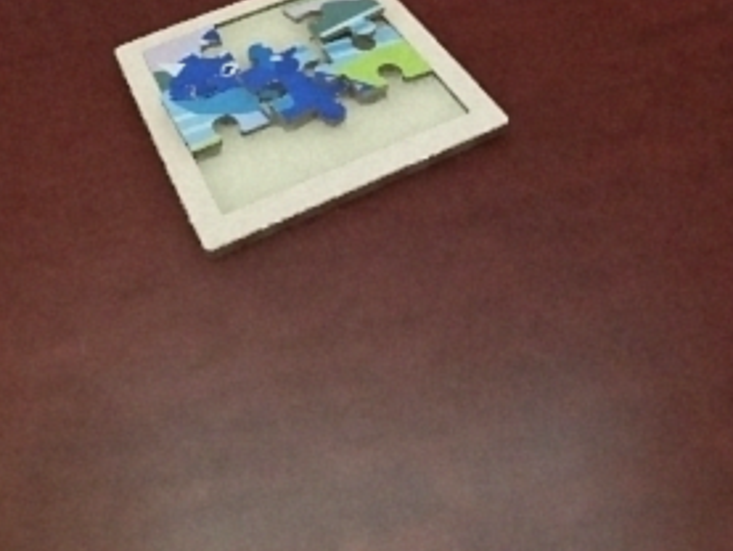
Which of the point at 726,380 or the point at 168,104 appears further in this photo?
the point at 168,104

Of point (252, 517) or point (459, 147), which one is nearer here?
point (252, 517)

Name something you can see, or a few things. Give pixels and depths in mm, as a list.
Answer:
- cream puzzle board [427,109]: 255 mm

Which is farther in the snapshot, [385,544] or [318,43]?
[318,43]

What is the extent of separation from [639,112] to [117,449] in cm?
20.3

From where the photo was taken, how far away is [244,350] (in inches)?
8.33

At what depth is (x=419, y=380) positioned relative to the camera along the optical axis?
0.674 ft

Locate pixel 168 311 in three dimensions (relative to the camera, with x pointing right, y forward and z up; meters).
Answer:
(-0.057, 0.219, -0.011)

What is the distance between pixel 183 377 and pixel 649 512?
0.129m

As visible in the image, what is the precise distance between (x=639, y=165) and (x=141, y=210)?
0.164 meters

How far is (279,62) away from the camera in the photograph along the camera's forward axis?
0.263 metres

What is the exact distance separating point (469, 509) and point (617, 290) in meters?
0.079

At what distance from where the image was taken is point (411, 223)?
234 millimetres

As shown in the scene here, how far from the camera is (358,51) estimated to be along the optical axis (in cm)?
26.5

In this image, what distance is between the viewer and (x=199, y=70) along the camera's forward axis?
266 mm

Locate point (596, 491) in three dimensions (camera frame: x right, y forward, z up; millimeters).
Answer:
(58, 186, -56)

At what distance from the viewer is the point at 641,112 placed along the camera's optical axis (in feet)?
0.843

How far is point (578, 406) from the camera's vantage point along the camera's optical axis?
0.654 ft
